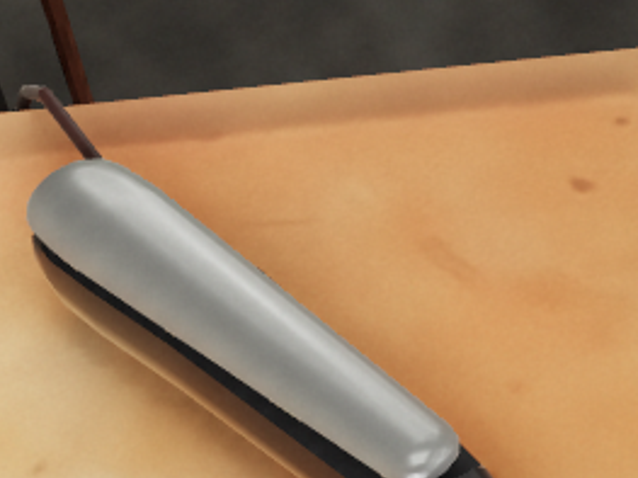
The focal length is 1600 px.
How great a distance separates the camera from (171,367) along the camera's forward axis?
163 mm

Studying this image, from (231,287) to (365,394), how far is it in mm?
19

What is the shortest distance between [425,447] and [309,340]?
0.056 feet

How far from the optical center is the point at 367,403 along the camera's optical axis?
0.149 meters

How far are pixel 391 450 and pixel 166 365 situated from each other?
0.030 meters

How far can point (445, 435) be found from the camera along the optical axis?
14.7 centimetres

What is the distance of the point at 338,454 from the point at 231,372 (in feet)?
0.046

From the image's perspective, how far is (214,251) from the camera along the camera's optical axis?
165 millimetres

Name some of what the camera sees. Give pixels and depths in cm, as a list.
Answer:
- silver casing (178, 287): 16.1 cm

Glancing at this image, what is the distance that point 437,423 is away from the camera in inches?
5.81

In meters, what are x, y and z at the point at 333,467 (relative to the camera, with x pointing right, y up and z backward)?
(0.001, -0.021, -0.149)

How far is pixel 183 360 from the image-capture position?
16.1 cm

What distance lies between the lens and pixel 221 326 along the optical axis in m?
0.158

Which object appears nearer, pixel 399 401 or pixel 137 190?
pixel 399 401

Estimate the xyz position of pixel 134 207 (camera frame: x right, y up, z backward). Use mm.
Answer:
(-20, 3, -169)

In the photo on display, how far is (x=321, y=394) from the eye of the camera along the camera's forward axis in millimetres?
151
